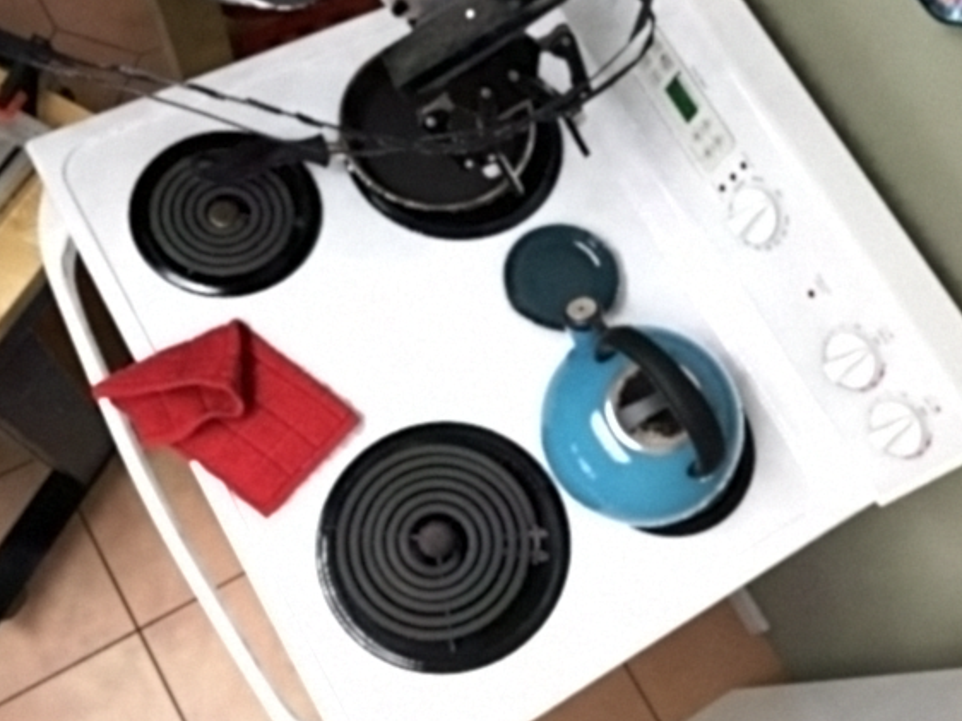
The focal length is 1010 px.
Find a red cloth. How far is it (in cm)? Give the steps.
Pixel: (235, 372)
Edges: (155, 352), (308, 477)
Size in the image = √((308 - 155)² + (477 - 352)²) = 198 px
Real size ≈ 18.7 cm
Distance = focal length · real size / size in the image = 1010 · 18.7 / 198 = 95.4 cm
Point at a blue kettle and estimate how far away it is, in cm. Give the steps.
Pixel: (630, 497)
Edges: (544, 388), (736, 460)
Size in the image = √((736 - 544)² + (460 - 388)²) = 205 px
Real size ≈ 19.7 cm
Distance = focal length · real size / size in the image = 1010 · 19.7 / 205 = 97.1 cm
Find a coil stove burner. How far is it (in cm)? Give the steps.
Pixel: (521, 497)
Edges: (415, 636), (453, 445)
Size in the image = √((453 - 415)² + (636 - 445)²) = 195 px
Real size ≈ 18.9 cm
Distance = focal length · real size / size in the image = 1010 · 18.9 / 195 = 97.9 cm
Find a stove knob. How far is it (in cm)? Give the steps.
Pixel: (894, 425)
Edges: (871, 423), (922, 432)
Size in the image = √((922 - 871)² + (432 - 423)²) = 52 px
Real size ≈ 4.8 cm
Distance = focal length · real size / size in the image = 1010 · 4.8 / 52 = 93.2 cm
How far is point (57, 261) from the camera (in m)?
1.075
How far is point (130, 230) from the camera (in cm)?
103.1
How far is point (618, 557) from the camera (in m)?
1.020
